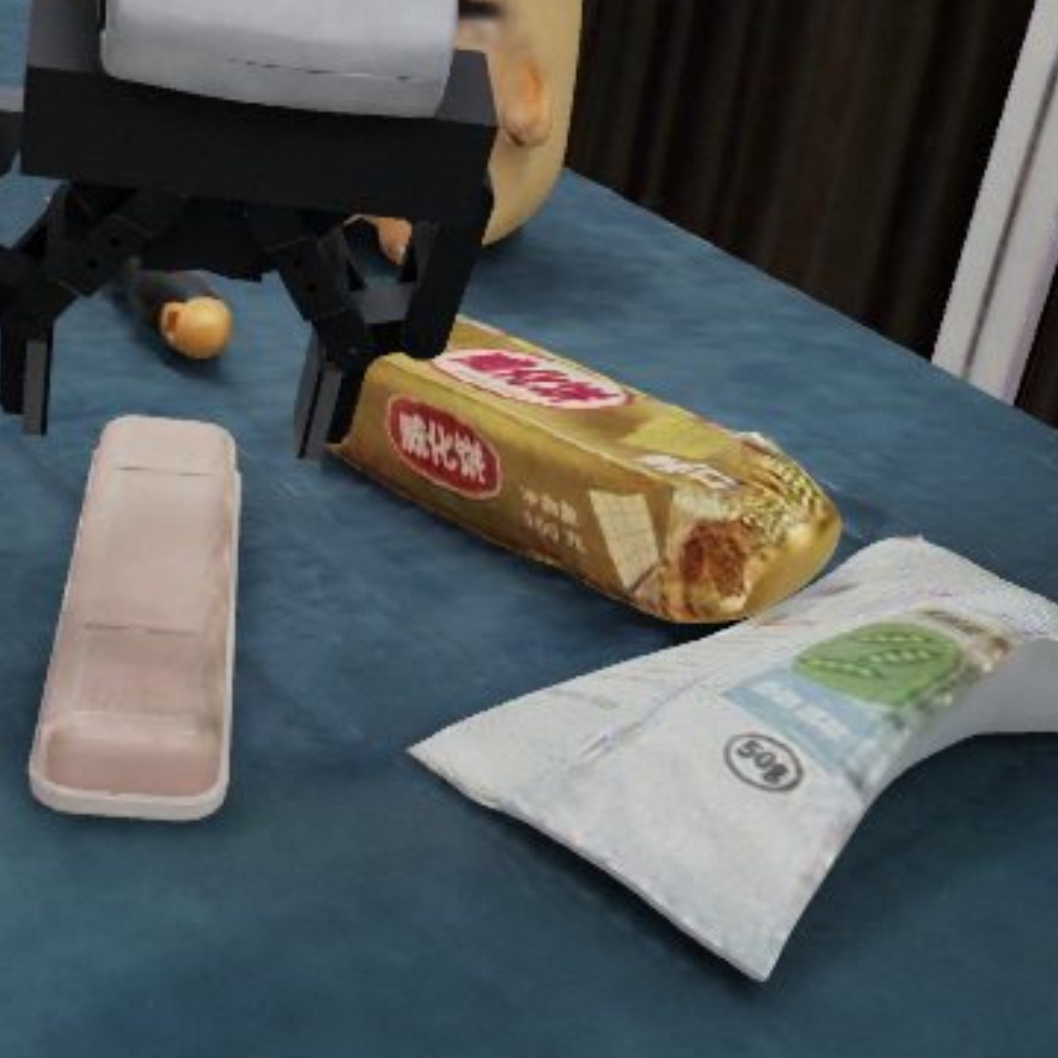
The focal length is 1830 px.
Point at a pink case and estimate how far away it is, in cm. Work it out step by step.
Position in the image: (145, 630)
Edge pixels: (68, 599), (229, 613)
Apparent size = √((229 - 68)² + (613 - 599)²) = 162 px
Real size ≈ 4.3 cm
Depth = focal length × real size / apparent size = 1830 × 4.3 / 162 = 48.6 cm
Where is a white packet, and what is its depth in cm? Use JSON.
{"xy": [724, 824], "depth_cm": 44.5}
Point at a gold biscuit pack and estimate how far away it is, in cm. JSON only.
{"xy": [695, 486], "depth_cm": 54.9}
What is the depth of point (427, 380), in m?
0.603
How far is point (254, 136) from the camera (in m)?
0.352
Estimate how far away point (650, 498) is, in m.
0.558
